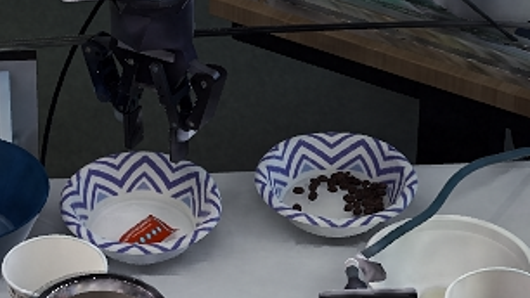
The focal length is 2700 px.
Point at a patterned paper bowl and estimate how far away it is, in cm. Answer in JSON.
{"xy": [97, 219], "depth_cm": 253.1}
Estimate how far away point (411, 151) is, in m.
4.119
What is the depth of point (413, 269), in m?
2.444
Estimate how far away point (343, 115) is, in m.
4.200
